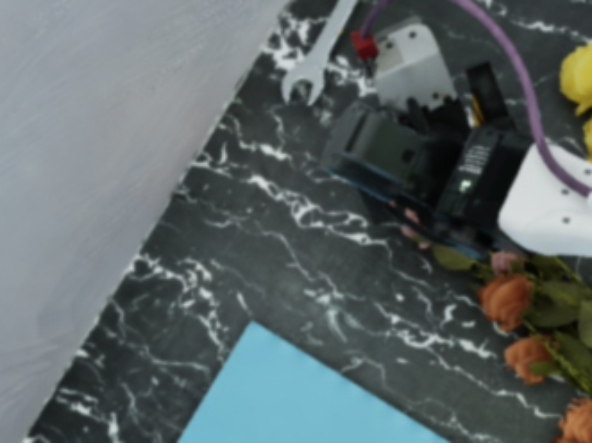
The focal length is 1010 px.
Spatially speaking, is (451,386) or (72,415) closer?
(451,386)

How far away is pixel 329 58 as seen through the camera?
3.378ft

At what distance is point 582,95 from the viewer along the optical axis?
918mm

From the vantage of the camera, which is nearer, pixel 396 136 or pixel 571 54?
pixel 396 136

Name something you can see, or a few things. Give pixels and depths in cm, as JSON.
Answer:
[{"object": "silver wrench", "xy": [315, 66], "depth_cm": 102.1}]

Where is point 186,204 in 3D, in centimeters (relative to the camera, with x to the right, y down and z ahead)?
(-11.2, -1.7, 103.0)

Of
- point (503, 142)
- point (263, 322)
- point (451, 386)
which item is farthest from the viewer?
point (263, 322)

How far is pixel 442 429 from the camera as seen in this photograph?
2.984 feet

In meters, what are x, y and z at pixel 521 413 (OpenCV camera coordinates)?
(0.200, 0.171, 0.896)

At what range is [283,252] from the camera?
990mm

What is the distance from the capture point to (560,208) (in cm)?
63.2

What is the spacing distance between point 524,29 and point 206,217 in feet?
1.19

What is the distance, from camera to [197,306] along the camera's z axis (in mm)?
999

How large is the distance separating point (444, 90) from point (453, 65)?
17.3 centimetres

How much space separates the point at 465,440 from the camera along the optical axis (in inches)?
35.51

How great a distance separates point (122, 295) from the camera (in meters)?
1.02

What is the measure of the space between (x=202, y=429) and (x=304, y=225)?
0.22m

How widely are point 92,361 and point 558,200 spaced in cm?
55.3
